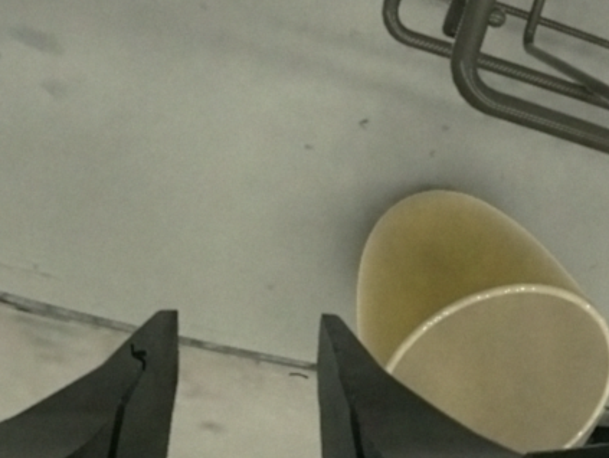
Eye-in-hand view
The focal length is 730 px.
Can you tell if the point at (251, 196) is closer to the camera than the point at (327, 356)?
No

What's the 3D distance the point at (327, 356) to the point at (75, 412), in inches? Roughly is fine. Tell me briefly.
Somewhere around 2 in.

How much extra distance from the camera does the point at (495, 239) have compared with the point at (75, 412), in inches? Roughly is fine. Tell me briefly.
Just about 6 in.

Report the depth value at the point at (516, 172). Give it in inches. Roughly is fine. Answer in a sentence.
I'd estimate 12 in.

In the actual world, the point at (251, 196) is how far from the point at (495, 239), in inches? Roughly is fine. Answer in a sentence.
I get 4 in.

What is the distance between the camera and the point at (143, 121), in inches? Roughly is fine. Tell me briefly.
11 in or so.

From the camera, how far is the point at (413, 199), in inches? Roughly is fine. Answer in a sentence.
It's about 11 in away.

